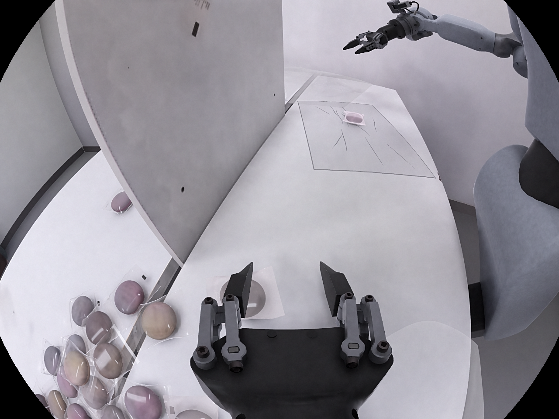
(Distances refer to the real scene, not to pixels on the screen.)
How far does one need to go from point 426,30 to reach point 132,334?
96.1 centimetres

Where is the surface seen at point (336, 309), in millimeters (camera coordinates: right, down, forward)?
(38, 68, 128)

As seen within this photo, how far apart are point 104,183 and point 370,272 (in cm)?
54.3

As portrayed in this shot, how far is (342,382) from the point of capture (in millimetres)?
63

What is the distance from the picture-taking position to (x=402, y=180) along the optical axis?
0.356 m

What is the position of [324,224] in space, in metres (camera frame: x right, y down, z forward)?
(0.063, 0.021, 0.292)

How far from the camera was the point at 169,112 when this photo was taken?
0.552 feet

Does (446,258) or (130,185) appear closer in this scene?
(130,185)

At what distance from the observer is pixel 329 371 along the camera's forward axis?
69 mm

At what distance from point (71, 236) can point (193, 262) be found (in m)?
0.290

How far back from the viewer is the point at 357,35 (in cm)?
69.3

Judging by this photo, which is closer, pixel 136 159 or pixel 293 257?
pixel 136 159

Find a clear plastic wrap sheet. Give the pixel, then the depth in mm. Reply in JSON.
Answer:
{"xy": [350, 153], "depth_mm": 408}

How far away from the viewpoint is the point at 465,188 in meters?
1.043

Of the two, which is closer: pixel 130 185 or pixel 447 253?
pixel 130 185

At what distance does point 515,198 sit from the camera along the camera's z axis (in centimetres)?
12.8

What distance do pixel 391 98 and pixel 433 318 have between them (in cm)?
84.5

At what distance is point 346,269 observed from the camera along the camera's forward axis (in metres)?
0.245
